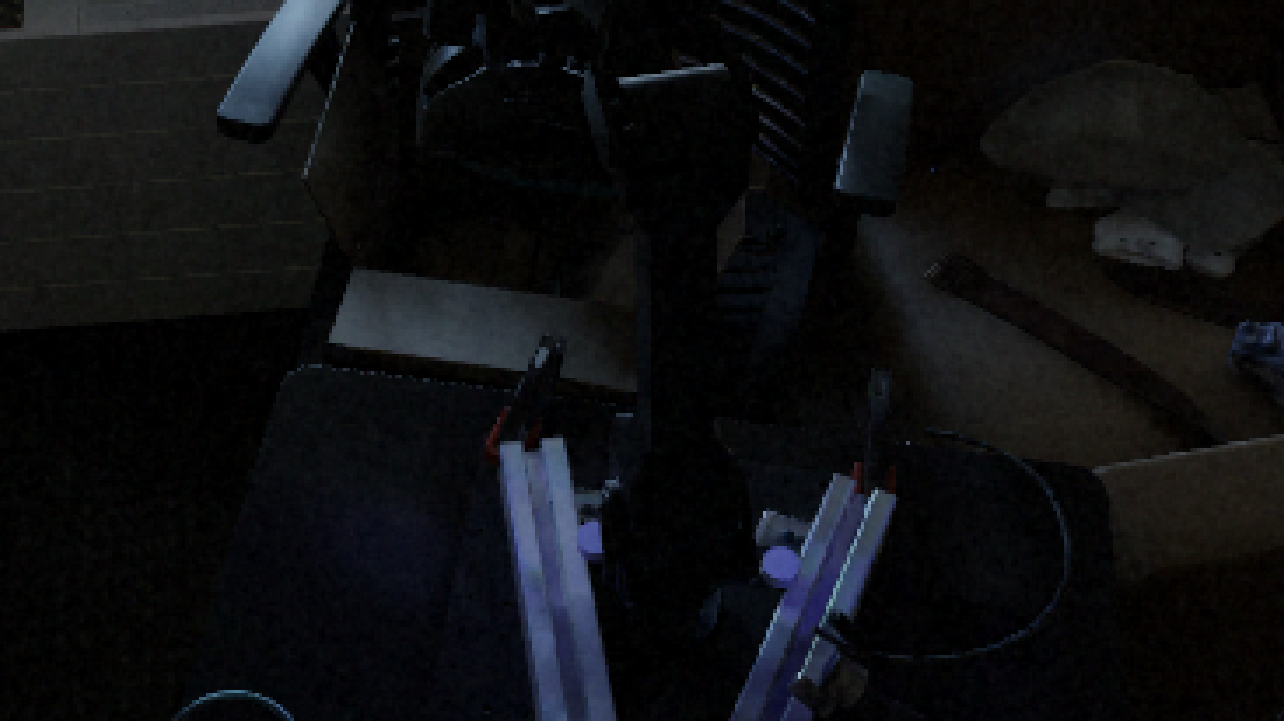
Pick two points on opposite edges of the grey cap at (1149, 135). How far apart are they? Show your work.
True size: about 13.8 cm
Endpoints: (1122, 205), (1172, 77)
Size in pixels = sqrt((1172 - 1122)^2 + (205 - 77)^2) = 137 px
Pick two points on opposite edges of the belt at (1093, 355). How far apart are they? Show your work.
True size: about 30.2 cm
Endpoints: (934, 261), (1220, 430)
Size in pixels = sqrt((1220 - 934)^2 + (430 - 261)^2) = 332 px
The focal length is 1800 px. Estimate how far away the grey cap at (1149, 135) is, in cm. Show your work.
Distance = focal length * true size / size in pixels = 1800 * 13.8 / 137 = 181.3 cm
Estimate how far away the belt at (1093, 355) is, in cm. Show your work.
Distance = focal length * true size / size in pixels = 1800 * 30.2 / 332 = 163.7 cm
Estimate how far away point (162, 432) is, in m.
2.191
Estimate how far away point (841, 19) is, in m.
1.551
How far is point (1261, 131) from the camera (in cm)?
192.0
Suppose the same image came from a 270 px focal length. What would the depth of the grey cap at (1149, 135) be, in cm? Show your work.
Distance = focal length * true size / size in pixels = 270 * 13.8 / 137 = 27.2 cm
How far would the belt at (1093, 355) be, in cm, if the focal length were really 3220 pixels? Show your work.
Distance = focal length * true size / size in pixels = 3220 * 30.2 / 332 = 292.9 cm
